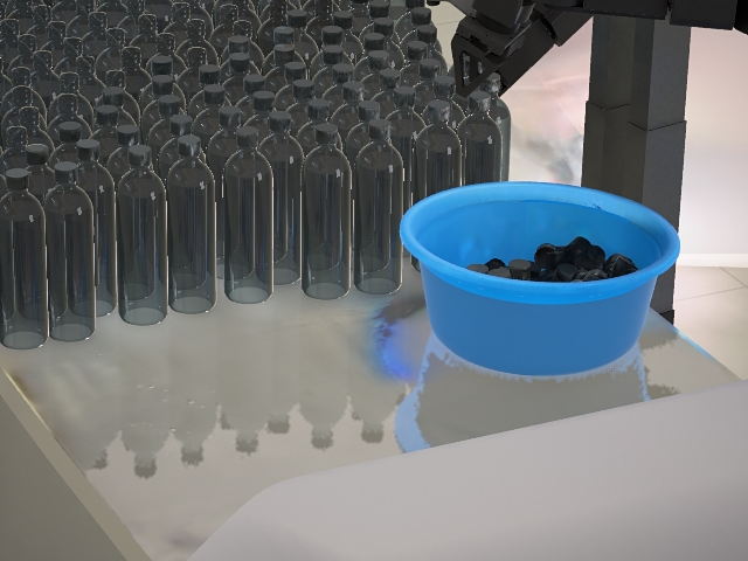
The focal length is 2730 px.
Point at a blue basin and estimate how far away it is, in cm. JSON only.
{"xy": [485, 326], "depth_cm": 324.7}
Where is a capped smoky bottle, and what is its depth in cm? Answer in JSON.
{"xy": [256, 265], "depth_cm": 341.9}
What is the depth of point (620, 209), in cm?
343.6
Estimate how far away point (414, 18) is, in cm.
376.3
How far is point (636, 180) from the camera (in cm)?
396.5
